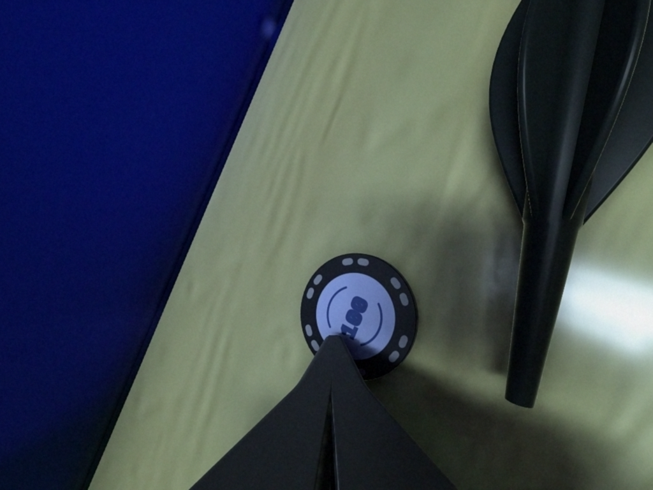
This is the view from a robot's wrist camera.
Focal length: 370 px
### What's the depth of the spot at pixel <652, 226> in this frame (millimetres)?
89 millimetres

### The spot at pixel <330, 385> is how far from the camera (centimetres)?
8.0 centimetres

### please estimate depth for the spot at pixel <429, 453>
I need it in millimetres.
107 millimetres

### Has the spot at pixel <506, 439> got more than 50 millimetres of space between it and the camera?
yes

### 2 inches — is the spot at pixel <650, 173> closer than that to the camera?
no

